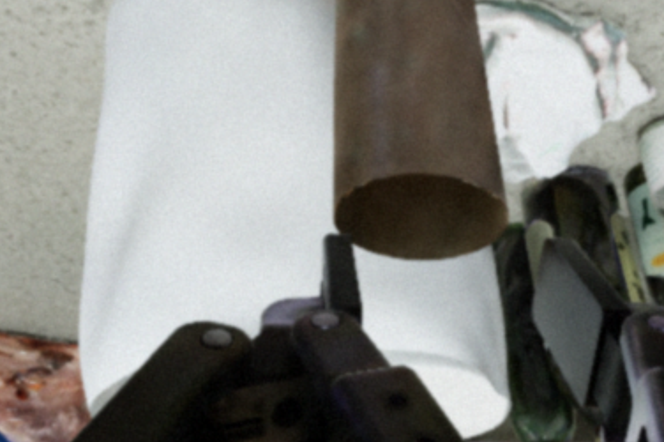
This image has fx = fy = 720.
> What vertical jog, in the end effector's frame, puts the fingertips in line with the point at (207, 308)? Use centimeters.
You'd move 4.5 cm down.
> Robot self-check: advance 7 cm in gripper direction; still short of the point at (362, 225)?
no
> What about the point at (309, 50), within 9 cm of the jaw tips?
no
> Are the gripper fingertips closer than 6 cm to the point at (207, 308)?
no
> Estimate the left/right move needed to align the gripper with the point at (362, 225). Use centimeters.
Roughly 1.6 cm left.
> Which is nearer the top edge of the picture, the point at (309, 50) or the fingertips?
The point at (309, 50) is nearer the top of the picture than the fingertips.
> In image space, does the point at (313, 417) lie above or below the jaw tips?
In the image, the point at (313, 417) is below the jaw tips.
